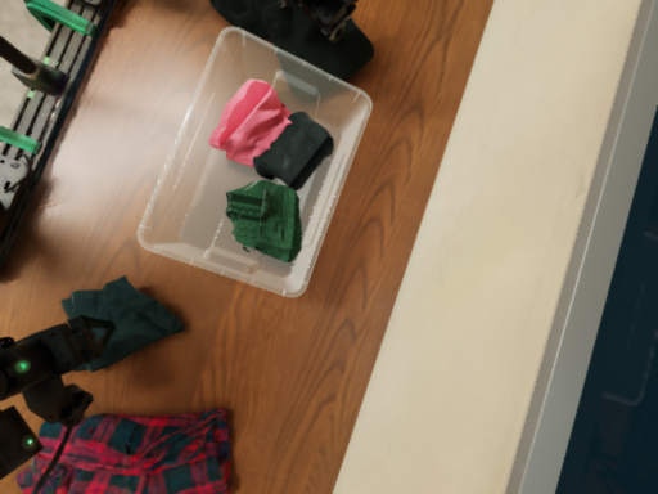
Q: Estimate the distance that separates the pink cloth at pixel [247, 111] and the green folded cloth at pixel [262, 223]. (Unit: millimeters) Number only.
A: 214
Q: depth from camera for the green folded cloth at pixel [262, 223]
(Unit: millimeters) Number only.
A: 511
Q: what depth is the pink cloth at pixel [247, 111] at
(Unit: millimeters) Number only.
A: 539
Q: Depth to the small black folded cloth at pixel [296, 157], please. (Unit: millimeters) Number only.
A: 542
Q: distance the spot at [233, 205] and the small black folded cloth at pixel [296, 157]
(Unit: millimeters) Number only.
A: 146
Q: Is the spot at [130, 265] more distant from the camera than 1000 mm?
A: no
